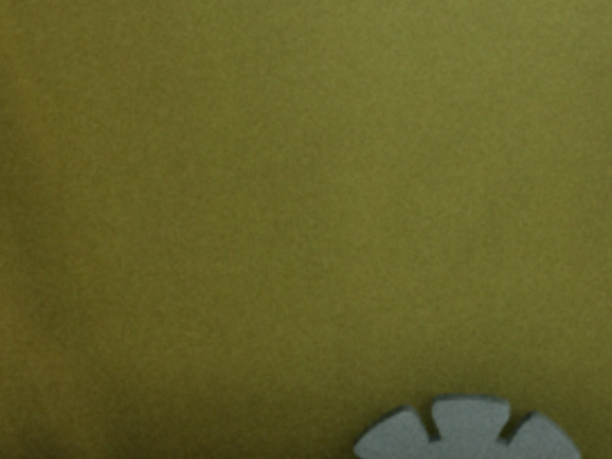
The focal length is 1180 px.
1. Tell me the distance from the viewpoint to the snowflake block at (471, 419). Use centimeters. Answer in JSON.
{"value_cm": 14.2}
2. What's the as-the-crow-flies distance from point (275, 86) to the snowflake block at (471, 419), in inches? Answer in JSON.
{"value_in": 1.9}
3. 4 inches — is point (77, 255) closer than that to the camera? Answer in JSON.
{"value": false}
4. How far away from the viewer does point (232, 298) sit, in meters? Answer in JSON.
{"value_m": 0.140}
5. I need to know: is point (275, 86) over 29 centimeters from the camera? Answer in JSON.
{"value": false}
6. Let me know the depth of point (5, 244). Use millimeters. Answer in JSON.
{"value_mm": 140}
